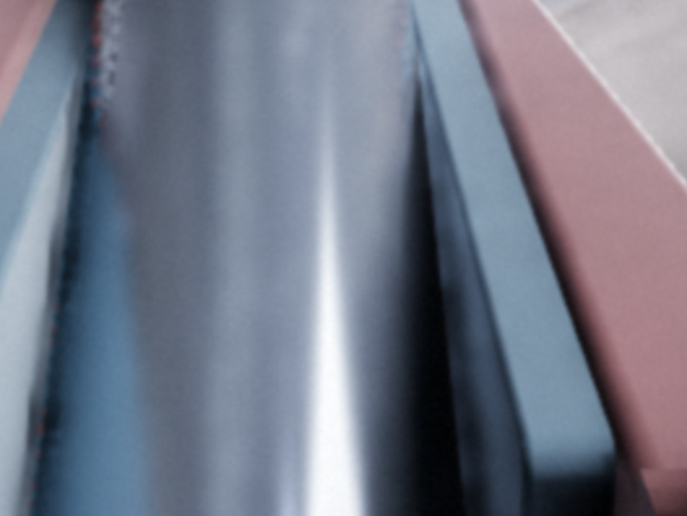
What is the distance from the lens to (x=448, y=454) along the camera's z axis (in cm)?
7.3

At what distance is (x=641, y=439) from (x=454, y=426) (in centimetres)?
2.3

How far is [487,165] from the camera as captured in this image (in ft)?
0.26

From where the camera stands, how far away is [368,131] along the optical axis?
0.08m

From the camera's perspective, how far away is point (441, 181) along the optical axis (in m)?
0.08

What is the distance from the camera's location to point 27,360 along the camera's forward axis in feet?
0.24

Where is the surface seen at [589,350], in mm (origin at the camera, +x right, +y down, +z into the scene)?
(9, 3, 61)

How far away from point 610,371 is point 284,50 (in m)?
0.03

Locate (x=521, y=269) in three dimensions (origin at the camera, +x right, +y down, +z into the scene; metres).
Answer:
(0.007, 0.000, 0.068)

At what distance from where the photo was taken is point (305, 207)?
3.02 inches

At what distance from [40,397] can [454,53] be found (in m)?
0.03

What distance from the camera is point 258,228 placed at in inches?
2.96

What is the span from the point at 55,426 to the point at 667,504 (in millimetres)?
31

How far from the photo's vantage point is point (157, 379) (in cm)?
6.9

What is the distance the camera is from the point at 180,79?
84 millimetres

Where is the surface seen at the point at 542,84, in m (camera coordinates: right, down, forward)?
(0.010, -0.009, 0.088)

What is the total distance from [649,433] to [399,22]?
44 mm
